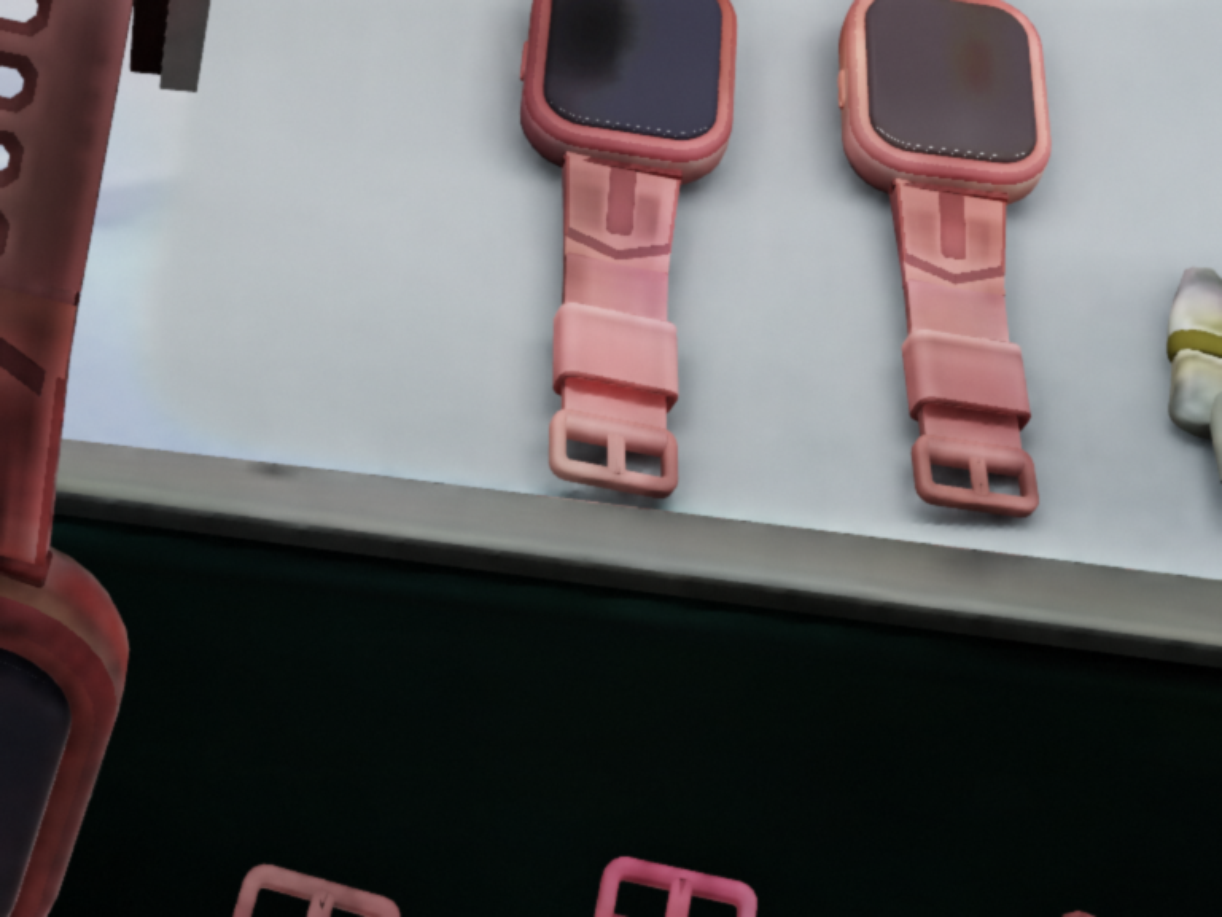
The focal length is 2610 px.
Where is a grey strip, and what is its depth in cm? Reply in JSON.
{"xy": [554, 553], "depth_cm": 47.6}
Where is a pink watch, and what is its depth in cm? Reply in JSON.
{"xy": [621, 70], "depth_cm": 54.2}
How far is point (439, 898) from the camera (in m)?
0.443
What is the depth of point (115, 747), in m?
0.448
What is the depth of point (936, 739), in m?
0.476
